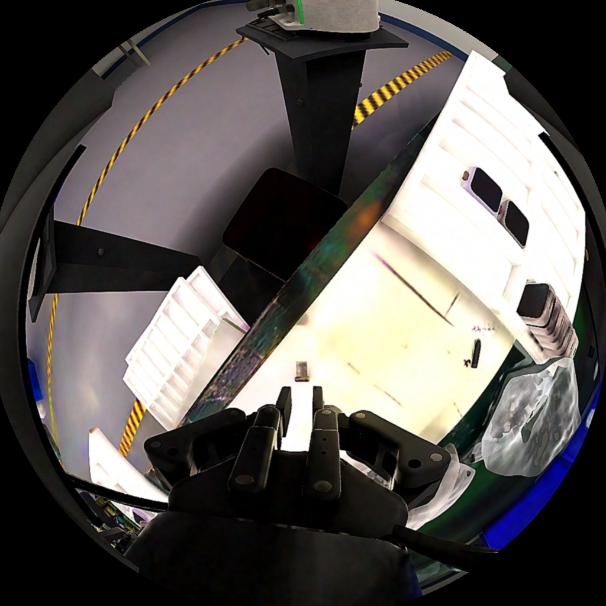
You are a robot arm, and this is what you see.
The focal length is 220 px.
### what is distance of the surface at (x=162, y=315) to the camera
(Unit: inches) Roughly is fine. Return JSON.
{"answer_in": 25}

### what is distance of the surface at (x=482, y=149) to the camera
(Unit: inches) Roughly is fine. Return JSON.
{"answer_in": 6}

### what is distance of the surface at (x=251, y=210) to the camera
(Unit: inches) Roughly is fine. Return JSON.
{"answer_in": 23}

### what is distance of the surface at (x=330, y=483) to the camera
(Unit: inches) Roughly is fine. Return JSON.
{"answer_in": 2}

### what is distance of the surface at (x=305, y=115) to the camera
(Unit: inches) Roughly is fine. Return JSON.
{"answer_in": 15}

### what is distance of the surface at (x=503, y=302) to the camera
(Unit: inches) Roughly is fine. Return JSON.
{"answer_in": 6}

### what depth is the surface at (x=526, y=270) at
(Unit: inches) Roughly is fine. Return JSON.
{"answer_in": 6}

